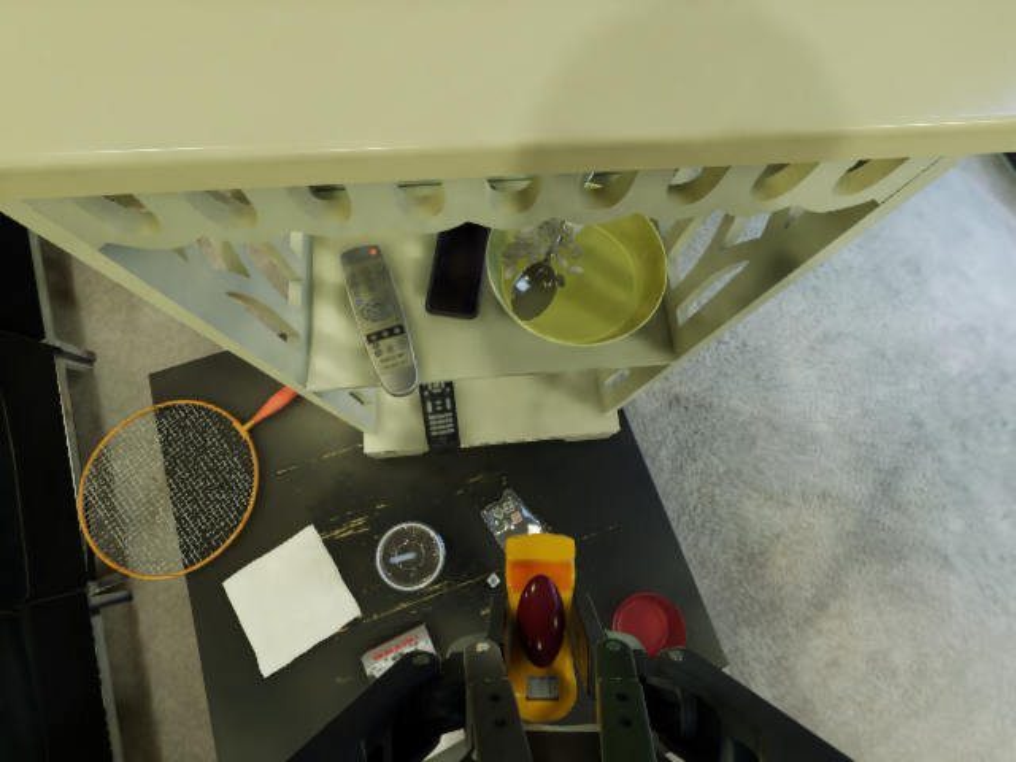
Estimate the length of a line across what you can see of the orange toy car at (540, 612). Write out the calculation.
Real size ≈ 7.1 cm
Opposite edges: (540, 533), (542, 722)
Apparent size = √((542 - 540)² + (722 - 533)²) = 189 px
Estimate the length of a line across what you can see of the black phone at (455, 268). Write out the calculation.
Real size ≈ 5.5 cm
Opposite edges: (432, 265), (485, 274)
Apparent size = √((485 - 432)² + (274 - 265)²) = 54 px
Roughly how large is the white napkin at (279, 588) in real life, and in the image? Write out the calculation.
Real size ≈ 16.7 cm
Opposite edges: (260, 557), (315, 644)
Apparent size = √((315 - 260)² + (644 - 557)²) = 103 px
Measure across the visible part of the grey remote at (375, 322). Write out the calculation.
Real size ≈ 4.6 cm
Opposite edges: (358, 329), (404, 313)
Apparent size = √((404 - 358)² + (329 - 313)²) = 49 px
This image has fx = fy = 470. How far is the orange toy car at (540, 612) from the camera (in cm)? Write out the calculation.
Depth = focal length × real size / apparent size = 470 × 7.1 / 189 = 17.7 cm
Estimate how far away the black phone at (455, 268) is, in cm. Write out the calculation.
Depth = focal length × real size / apparent size = 470 × 5.5 / 54 = 47.9 cm
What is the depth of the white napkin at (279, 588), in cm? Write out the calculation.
Depth = focal length × real size / apparent size = 470 × 16.7 / 103 = 76.2 cm
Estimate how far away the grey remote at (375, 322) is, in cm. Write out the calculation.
Depth = focal length × real size / apparent size = 470 × 4.6 / 49 = 44.1 cm
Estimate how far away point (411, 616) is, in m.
0.779
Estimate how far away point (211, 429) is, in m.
0.833
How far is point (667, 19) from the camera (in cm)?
15.3
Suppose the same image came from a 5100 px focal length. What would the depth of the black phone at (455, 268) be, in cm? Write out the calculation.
Depth = focal length × real size / apparent size = 5100 × 5.5 / 54 = 519.4 cm
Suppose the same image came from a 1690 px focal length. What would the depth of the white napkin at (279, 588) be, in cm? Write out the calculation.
Depth = focal length × real size / apparent size = 1690 × 16.7 / 103 = 274.0 cm
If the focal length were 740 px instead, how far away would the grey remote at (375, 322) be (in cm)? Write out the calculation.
Depth = focal length × real size / apparent size = 740 × 4.6 / 49 = 69.5 cm
